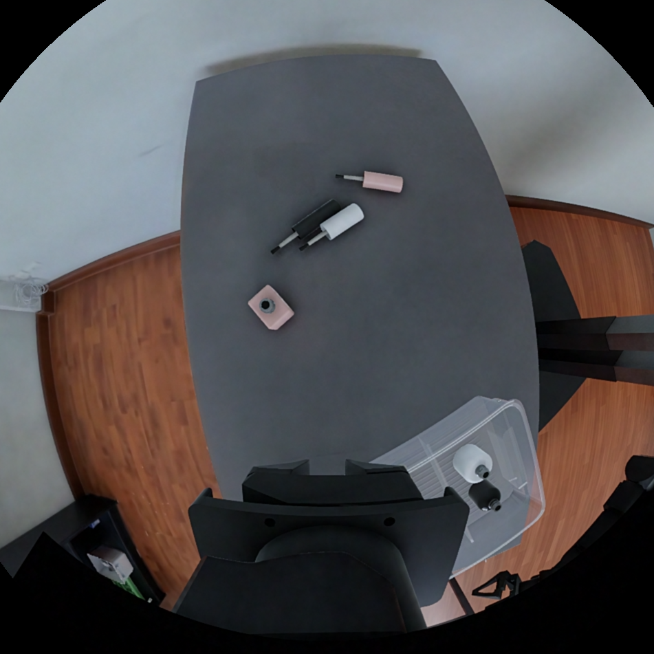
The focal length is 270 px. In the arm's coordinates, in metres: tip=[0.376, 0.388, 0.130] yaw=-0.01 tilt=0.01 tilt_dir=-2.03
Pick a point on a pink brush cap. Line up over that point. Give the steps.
Pink brush cap: at (375, 182)
Going straight down, the gripper lands at: (327, 428)
Offset right in the picture: about 0.049 m
Offset up in the picture: about 0.252 m
Picture right, in the arm's axes = (cos(yaw), sin(yaw)) = (cos(-0.01), sin(-0.01)) = (1.000, -0.010)
Picture up, in the arm's axes = (-sin(yaw), cos(yaw)) = (0.010, 1.000)
Move = offset right * picture right + offset up * picture up = 0.049 * (1.000, -0.010) + 0.252 * (0.010, 1.000) = (0.052, 0.252) m
Target = tip + move = (0.376, 0.388) + (0.052, 0.252) = (0.428, 0.640) m
Length of the move = sqrt(0.052^2 + 0.252^2) = 0.257 m
Lined up before moving (within 0.02 m)? 0.257 >= 0.02, so no
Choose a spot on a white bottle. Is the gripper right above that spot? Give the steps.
White bottle: at (471, 470)
Going straight down, the gripper lands at: (327, 428)
Offset right in the picture: about 0.146 m
Offset up in the picture: about -0.045 m
Picture right, in the arm's axes = (cos(yaw), sin(yaw)) = (cos(-0.01), sin(-0.01)) = (1.000, -0.010)
Picture up, in the arm's axes = (-sin(yaw), cos(yaw)) = (0.010, 1.000)
Move = offset right * picture right + offset up * picture up = 0.146 * (1.000, -0.010) + (-0.045) * (0.010, 1.000) = (0.146, -0.046) m
Target = tip + move = (0.376, 0.388) + (0.146, -0.046) = (0.522, 0.342) m
Length of the move = sqrt(0.146^2 + (-0.046)^2) = 0.153 m
Lined up (within 0.02 m)? 0.153 >= 0.02, so no
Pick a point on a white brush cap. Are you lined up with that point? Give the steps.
White brush cap: at (353, 212)
Going straight down, the gripper lands at: (327, 428)
Offset right in the picture: about 0.026 m
Offset up in the picture: about 0.213 m
Picture right, in the arm's axes = (cos(yaw), sin(yaw)) = (cos(-0.01), sin(-0.01)) = (1.000, -0.010)
Picture up, in the arm's axes = (-sin(yaw), cos(yaw)) = (0.010, 1.000)
Move = offset right * picture right + offset up * picture up = 0.026 * (1.000, -0.010) + 0.213 * (0.010, 1.000) = (0.028, 0.213) m
Target = tip + move = (0.376, 0.388) + (0.028, 0.213) = (0.404, 0.601) m
Length of the move = sqrt(0.028^2 + 0.213^2) = 0.215 m
Lined up (within 0.02 m)? 0.215 >= 0.02, so no
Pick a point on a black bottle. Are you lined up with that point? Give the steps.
Black bottle: at (478, 492)
Going straight down, the gripper lands at: (327, 428)
Offset right in the picture: about 0.172 m
Offset up in the picture: about -0.085 m
Picture right, in the arm's axes = (cos(yaw), sin(yaw)) = (cos(-0.01), sin(-0.01)) = (1.000, -0.010)
Picture up, in the arm's axes = (-sin(yaw), cos(yaw)) = (0.010, 1.000)
Move = offset right * picture right + offset up * picture up = 0.172 * (1.000, -0.010) + (-0.085) * (0.010, 1.000) = (0.171, -0.087) m
Target = tip + move = (0.376, 0.388) + (0.171, -0.087) = (0.547, 0.301) m
Length of the move = sqrt(0.171^2 + (-0.087)^2) = 0.192 m
Lined up (within 0.02 m)? 0.192 >= 0.02, so no
